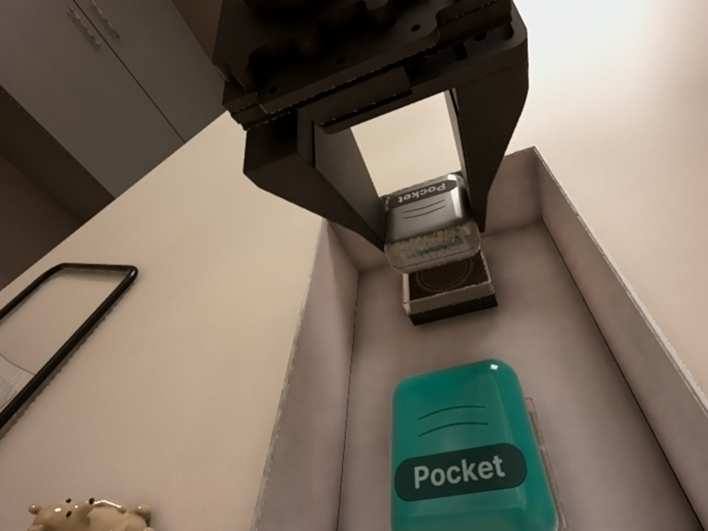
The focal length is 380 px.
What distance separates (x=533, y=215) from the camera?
0.639ft

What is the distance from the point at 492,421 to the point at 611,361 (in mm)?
68

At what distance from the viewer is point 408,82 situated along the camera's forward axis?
99 mm

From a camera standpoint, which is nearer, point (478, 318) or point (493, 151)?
point (493, 151)

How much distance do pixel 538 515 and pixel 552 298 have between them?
0.335 feet

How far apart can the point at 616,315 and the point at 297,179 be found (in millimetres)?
115

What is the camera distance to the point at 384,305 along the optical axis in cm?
20.3

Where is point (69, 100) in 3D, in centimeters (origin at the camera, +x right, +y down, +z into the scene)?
(-107.8, -63.5, 157.7)

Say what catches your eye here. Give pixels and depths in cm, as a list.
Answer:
- grey case (424, 217): 15.7 cm

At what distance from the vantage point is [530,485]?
0.084 meters

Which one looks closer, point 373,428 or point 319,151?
point 319,151

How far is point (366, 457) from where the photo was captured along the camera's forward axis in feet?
0.486

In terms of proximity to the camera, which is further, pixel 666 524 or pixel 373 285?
pixel 373 285

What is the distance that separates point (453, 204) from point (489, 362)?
70 millimetres

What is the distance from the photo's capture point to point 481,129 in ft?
0.367

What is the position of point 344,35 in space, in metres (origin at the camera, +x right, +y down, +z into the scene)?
(-0.002, -0.061, 0.101)

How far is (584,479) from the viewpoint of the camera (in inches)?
4.37

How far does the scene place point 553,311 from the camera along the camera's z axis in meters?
0.156
